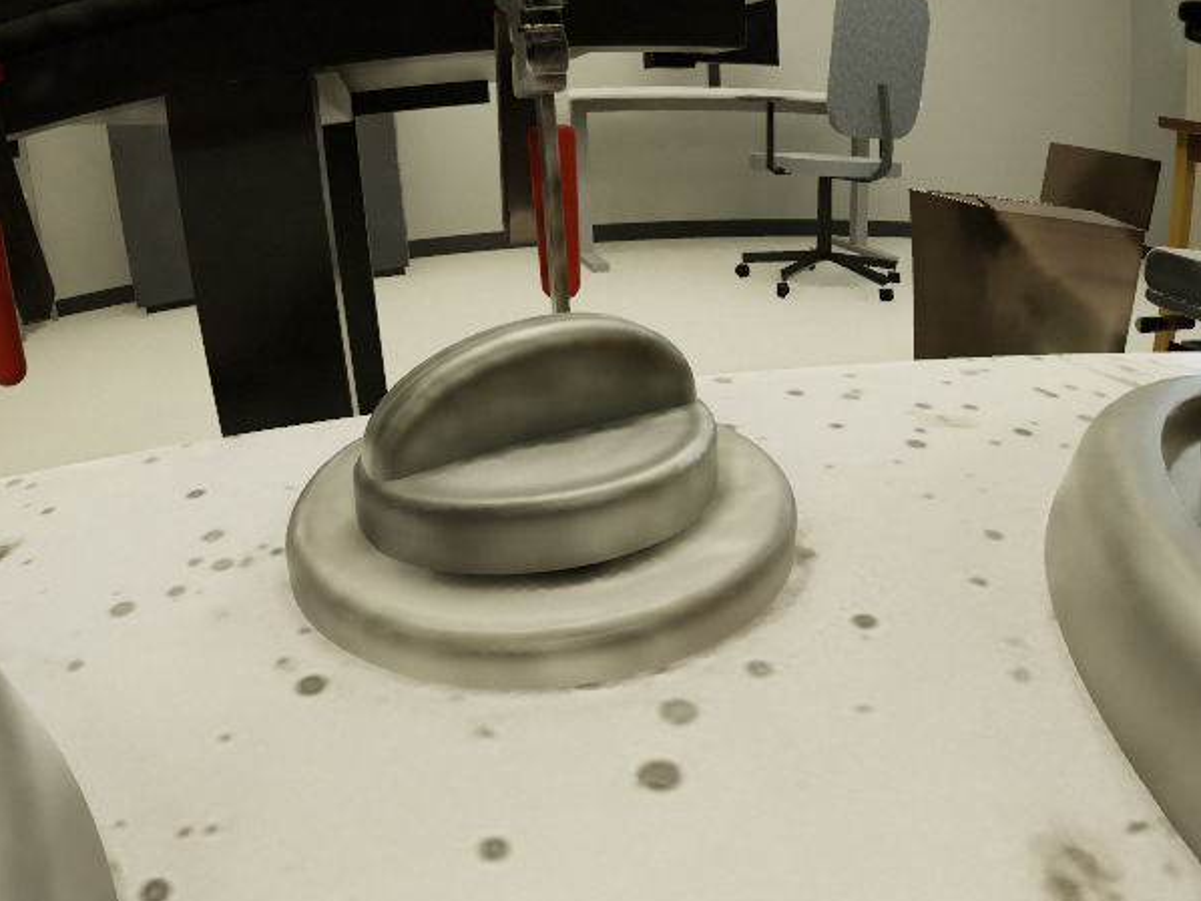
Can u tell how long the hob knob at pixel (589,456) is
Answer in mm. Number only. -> 35
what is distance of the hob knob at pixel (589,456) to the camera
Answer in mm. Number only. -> 75
